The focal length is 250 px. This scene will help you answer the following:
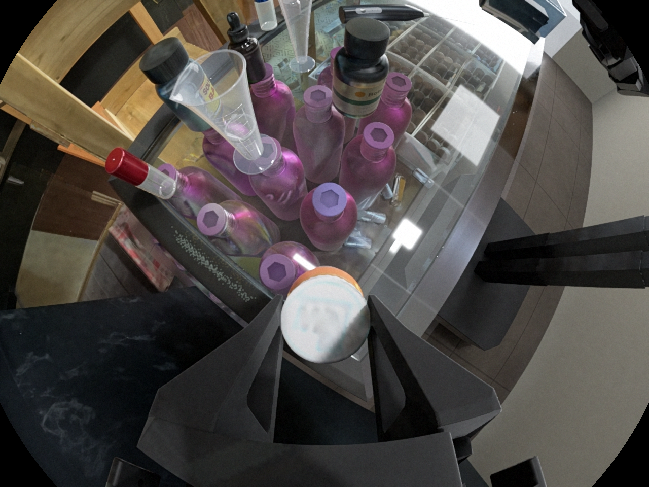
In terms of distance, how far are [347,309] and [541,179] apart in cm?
184.3

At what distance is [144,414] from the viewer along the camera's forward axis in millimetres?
322

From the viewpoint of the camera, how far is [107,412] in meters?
0.254

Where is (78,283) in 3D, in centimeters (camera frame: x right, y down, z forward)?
(-161.2, 26.4, 104.7)

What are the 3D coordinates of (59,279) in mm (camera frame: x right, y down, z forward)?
(-1589, 217, 868)

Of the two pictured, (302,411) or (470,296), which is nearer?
(302,411)

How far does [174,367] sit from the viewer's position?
1.725 ft

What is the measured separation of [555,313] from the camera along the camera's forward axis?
1085 mm

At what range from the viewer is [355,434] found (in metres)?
0.763

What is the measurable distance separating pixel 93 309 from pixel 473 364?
162.8cm

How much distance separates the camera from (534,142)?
1200mm

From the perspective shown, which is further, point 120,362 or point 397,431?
point 120,362

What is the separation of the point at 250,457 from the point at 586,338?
1.686 meters

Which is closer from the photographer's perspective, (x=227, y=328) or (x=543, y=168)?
(x=227, y=328)

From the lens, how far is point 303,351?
0.351ft

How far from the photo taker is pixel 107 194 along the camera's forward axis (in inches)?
39.63

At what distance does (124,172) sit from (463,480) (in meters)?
1.551
